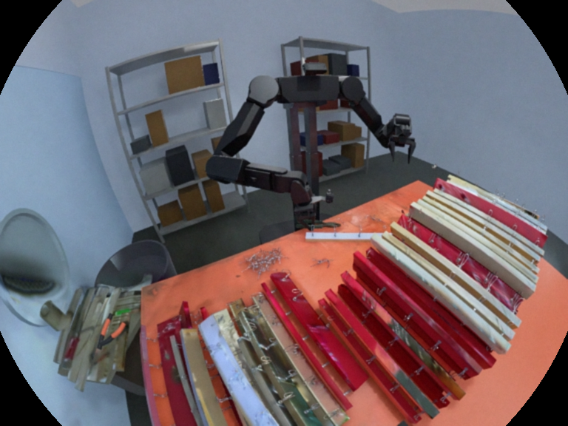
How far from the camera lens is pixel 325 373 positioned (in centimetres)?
33.6

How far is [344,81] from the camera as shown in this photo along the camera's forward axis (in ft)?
2.545

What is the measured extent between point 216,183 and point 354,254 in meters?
1.873

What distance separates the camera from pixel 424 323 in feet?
0.956

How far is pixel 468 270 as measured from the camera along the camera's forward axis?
32.2 cm

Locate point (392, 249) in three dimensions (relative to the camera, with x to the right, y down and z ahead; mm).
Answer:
(222, 75, 391)

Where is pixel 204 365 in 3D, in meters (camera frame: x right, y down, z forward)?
(-0.166, 0.318, 0.340)

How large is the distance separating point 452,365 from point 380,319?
18.8 centimetres

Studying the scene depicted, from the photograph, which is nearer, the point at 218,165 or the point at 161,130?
the point at 218,165

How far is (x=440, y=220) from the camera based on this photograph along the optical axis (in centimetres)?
39.5

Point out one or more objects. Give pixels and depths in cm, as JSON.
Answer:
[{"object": "beige bar", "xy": [320, 392], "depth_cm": 31.5}, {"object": "red hanger bar", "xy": [390, 302], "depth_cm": 37.5}]

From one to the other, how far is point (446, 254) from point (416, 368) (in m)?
0.255

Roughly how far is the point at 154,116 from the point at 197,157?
58.7cm

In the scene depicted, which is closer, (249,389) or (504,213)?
(249,389)

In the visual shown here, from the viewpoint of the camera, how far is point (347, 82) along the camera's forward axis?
78.0cm

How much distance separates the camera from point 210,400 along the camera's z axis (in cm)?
26.9

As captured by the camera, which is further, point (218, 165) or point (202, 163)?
point (202, 163)

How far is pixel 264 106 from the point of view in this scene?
74.8 centimetres
